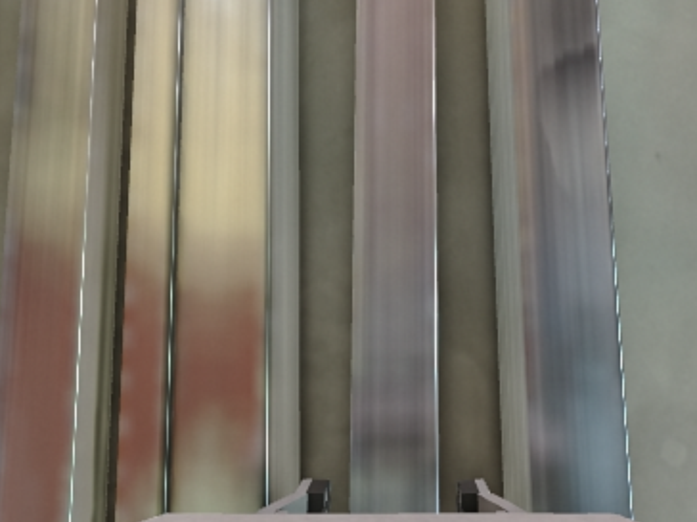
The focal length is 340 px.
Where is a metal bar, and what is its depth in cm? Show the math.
Pixel: (376, 488)
Edge pixels: (352, 245), (436, 245)
Size in the image = 436 - 352 = 84 px
Actual size ≈ 5.0 cm
Distance from the camera = focal length · actual size / size in the image = 340 · 5.0 / 84 = 20.2 cm
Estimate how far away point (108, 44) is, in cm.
22.3
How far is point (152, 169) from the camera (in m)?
0.18
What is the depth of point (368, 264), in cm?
20.1
